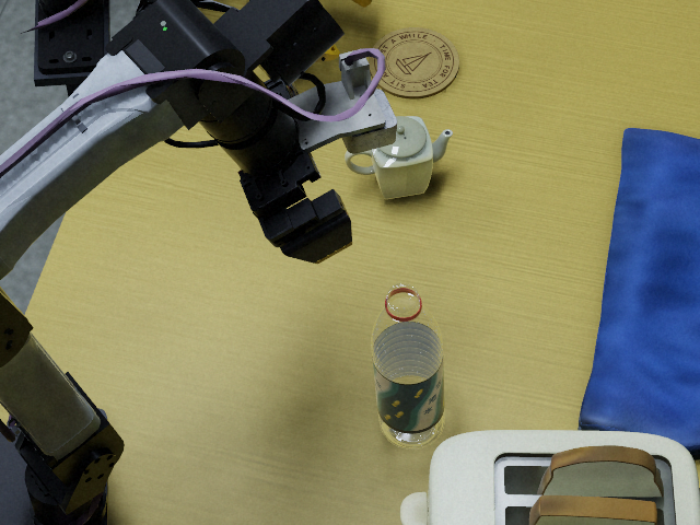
**Question:** The bread slice @ <640, 480> to the white square teapot @ <386, 172>, how far?
**Answer:** Best guess: 1.6 feet.

**Question:** Tell me which of the bread slice @ <640, 480> and pixel <596, 37> sits nearer to the lens.
**Answer:** That's the bread slice @ <640, 480>.

**Question:** Is the round coaster @ <419, 74> further back in the scene than the water bottle @ <420, 415>? Write 1 for yes and 0 for no.
**Answer:** 1

**Question:** How much is the distance from the round coaster @ <419, 74> to the water bottle @ <420, 415>?
**Answer:** That's roughly 1.5 feet.

**Question:** Is the white square teapot @ <386, 172> set back farther from the camera than pixel <282, 78>? Write 1 for yes and 0 for no.
**Answer:** 1

